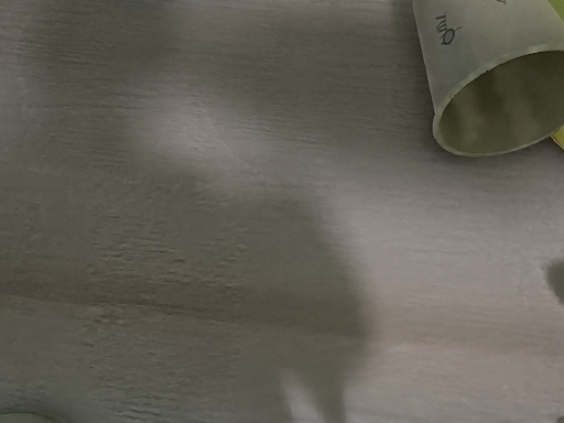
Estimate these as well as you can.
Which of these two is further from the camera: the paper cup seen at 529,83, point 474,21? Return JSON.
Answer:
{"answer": "paper cup seen at 529,83"}
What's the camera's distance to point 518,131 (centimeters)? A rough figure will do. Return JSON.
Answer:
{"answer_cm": 28}
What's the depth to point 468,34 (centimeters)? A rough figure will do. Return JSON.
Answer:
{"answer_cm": 24}
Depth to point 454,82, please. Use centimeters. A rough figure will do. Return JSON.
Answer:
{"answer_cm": 24}
